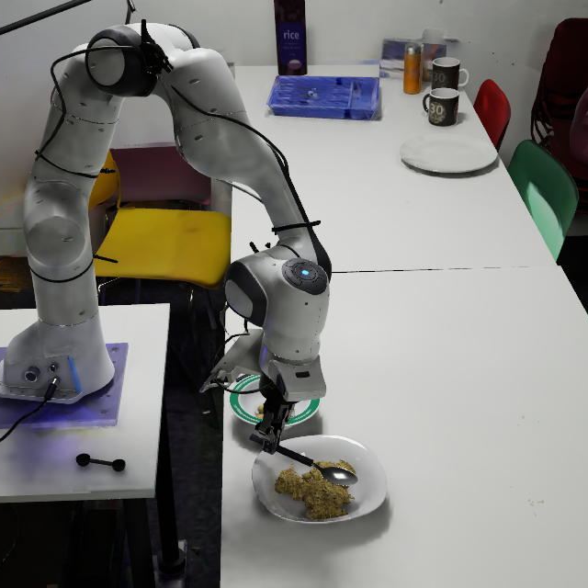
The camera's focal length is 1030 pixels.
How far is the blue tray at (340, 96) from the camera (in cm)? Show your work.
True size ≈ 33.9 cm
Edges: (269, 94), (378, 99)
Size in pixels = √((378 - 269)² + (99 - 94)²) = 109 px
Depth = focal length × true size / size in pixels = 1030 × 33.9 / 109 = 320.3 cm
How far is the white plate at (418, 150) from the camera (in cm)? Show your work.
True size ≈ 26.1 cm
Edges: (399, 152), (496, 152)
Size in pixels = 496 - 399 = 97 px
Depth = focal length × true size / size in pixels = 1030 × 26.1 / 97 = 277.1 cm
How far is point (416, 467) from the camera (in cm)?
173.3
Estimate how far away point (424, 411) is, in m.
1.86
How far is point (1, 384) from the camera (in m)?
1.90
